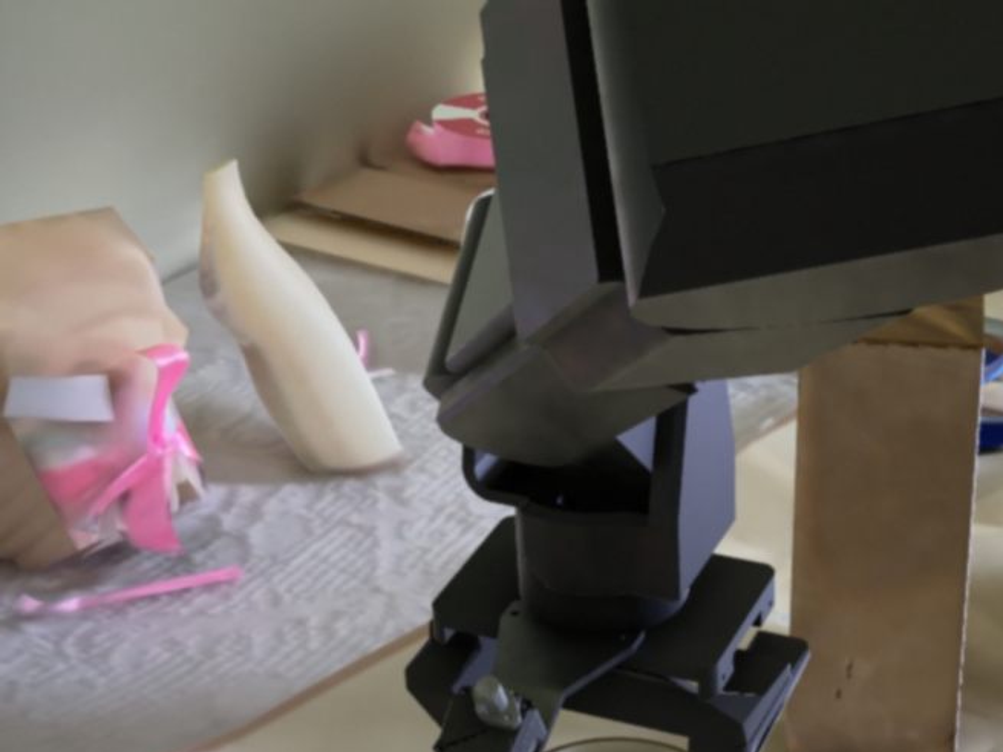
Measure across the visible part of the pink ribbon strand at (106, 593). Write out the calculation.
True size ≈ 9.5 cm
Endpoints: (12, 607), (240, 575)
Apparent size = √((240 - 12)² + (607 - 575)²) = 230 px
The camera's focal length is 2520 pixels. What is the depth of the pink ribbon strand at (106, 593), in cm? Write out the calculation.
Depth = focal length × true size / apparent size = 2520 × 9.5 / 230 = 104.1 cm
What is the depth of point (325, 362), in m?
1.139
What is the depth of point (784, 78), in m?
0.461
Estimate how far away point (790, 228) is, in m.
0.473
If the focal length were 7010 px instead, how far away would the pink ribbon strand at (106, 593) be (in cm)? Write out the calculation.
Depth = focal length × true size / apparent size = 7010 × 9.5 / 230 = 289.5 cm
